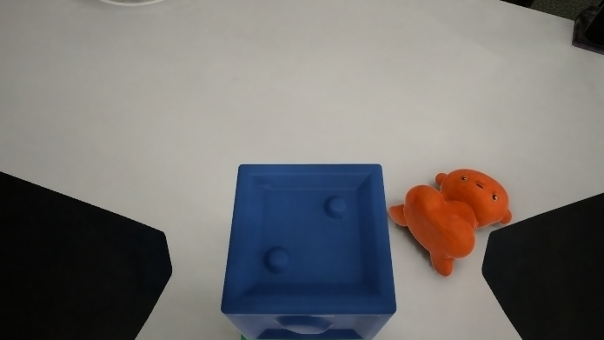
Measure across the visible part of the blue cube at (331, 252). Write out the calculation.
True size ≈ 5.3 cm
Endpoints: (227, 252), (391, 252)
Apparent size = 391 − 227 = 164 px
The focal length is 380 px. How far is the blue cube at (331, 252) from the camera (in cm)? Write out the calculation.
Depth = focal length × true size ÷ apparent size = 380 × 5.3 ÷ 164 = 12.3 cm
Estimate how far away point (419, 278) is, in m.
0.281
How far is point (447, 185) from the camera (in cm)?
29.2
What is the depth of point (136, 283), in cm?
7.3
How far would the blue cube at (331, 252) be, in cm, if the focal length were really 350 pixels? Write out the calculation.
Depth = focal length × true size ÷ apparent size = 350 × 5.3 ÷ 164 = 11.3 cm
